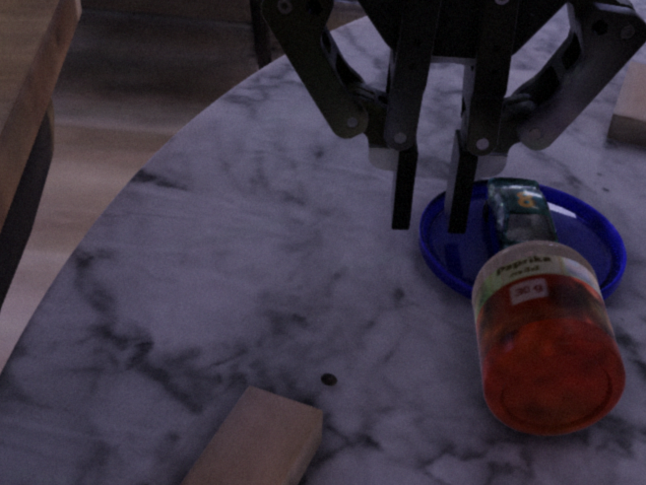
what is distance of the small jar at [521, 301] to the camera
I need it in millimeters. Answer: 249 mm.
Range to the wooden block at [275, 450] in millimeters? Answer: 235 mm.
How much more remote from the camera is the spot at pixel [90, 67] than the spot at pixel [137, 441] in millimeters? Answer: 1880 mm.
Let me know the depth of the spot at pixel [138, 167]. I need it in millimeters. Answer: 1764 mm.
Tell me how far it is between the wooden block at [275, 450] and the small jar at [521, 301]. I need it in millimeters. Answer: 87 mm.
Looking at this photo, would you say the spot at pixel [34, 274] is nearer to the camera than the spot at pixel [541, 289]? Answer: No.
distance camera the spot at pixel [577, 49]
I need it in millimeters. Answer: 289 mm.
